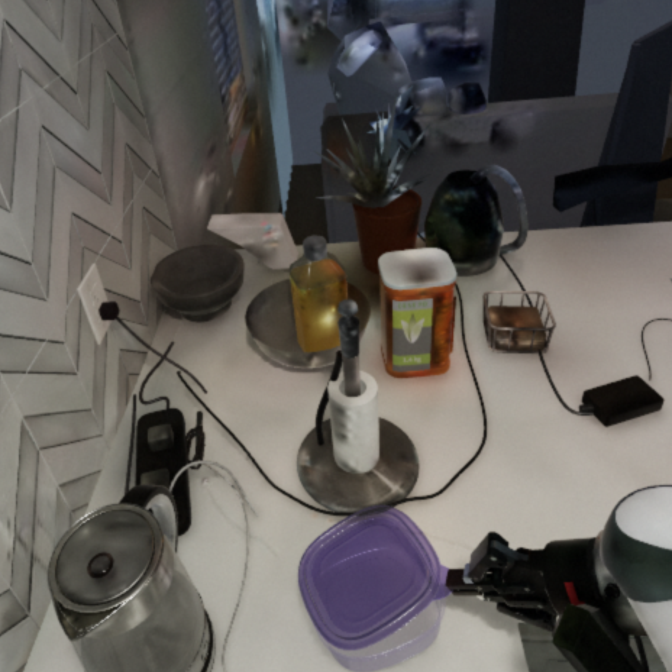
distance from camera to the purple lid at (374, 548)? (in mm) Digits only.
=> 805
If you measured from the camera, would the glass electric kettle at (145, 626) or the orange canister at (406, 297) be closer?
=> glass electric kettle
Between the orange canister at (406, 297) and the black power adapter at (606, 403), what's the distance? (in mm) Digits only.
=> 372
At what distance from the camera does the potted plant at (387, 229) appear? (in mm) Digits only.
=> 1303
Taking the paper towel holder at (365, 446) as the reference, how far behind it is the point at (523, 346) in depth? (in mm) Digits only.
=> 253
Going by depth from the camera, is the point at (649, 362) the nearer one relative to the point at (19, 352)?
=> No
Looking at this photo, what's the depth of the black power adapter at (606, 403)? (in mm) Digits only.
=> 1041
